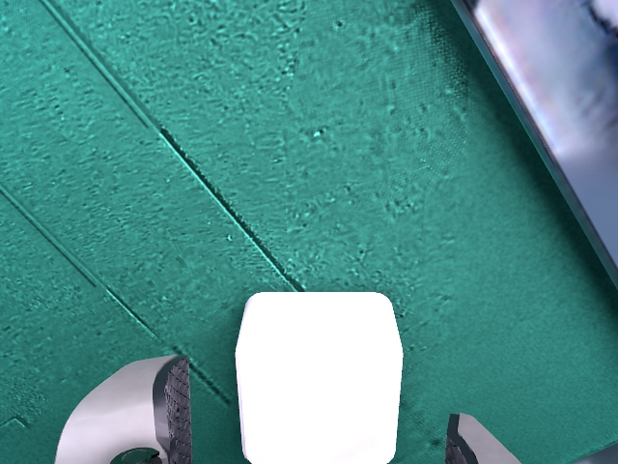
Compute the distance between the fingertips and the small white charger.
around 13 mm
Compute the distance between the fingertips and the surface at [141, 145].
around 94 mm
Compute the distance between the fingertips and the surface at [279, 121].
around 86 mm
Compute the distance between the fingertips and the surface at [210, 234].
around 66 mm
